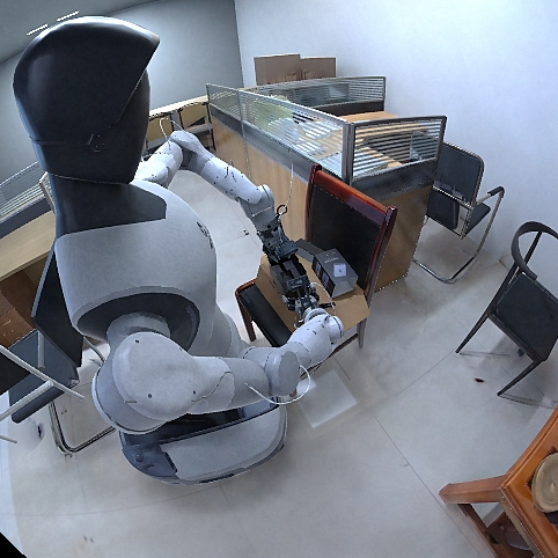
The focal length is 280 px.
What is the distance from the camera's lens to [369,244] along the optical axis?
94.9 centimetres

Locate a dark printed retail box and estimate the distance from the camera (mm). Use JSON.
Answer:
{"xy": [332, 281], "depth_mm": 1005}

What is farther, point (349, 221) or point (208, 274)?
point (349, 221)

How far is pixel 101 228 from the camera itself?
12.77 inches

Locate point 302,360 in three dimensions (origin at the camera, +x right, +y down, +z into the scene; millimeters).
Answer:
(52, 183, 606)

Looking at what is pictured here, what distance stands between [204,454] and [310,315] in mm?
632

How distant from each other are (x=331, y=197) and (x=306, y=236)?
293 mm

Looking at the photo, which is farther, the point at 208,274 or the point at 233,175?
the point at 233,175

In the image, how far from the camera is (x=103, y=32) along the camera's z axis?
0.166 meters

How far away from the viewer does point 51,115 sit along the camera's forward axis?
193 mm

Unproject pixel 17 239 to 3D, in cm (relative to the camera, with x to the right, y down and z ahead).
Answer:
(-173.5, -20.4, 126.1)

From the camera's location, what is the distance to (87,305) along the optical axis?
308mm

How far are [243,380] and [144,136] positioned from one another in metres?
0.390

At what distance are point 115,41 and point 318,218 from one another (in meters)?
1.034

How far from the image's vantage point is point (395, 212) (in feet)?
2.656

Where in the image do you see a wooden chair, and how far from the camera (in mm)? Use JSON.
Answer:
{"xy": [345, 206], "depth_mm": 982}

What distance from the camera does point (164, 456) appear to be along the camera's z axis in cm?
82.4

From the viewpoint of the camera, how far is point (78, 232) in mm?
307

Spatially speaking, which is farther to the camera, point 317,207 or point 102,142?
point 317,207
